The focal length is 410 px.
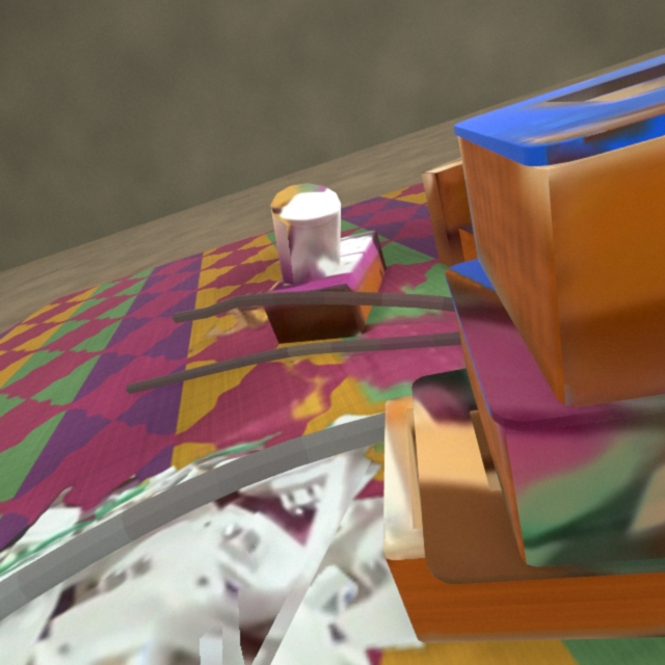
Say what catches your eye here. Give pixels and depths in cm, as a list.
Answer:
- blue slab (577,123): 5.8 cm

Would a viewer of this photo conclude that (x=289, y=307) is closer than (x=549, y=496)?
No

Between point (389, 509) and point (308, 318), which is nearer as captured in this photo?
point (389, 509)

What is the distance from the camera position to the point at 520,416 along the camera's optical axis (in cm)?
7.0

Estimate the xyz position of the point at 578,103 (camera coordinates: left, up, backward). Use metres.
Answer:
(-0.045, 0.042, -0.075)

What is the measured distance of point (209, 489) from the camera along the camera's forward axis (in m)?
0.167

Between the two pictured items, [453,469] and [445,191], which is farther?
[445,191]

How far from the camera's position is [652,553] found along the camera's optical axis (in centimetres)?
8.2

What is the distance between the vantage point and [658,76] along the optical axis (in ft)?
0.297

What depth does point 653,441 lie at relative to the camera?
0.069 m

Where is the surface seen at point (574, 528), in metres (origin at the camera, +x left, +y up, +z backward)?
(-0.047, -0.038, -0.081)

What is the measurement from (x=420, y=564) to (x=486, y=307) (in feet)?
0.218

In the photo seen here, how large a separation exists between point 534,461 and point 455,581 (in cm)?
3.8

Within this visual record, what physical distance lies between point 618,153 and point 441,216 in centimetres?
30.1

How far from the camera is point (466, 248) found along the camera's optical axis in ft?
1.043

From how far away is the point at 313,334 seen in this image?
1.020 feet

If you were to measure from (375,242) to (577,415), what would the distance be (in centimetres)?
32.4

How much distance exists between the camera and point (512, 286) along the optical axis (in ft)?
0.284
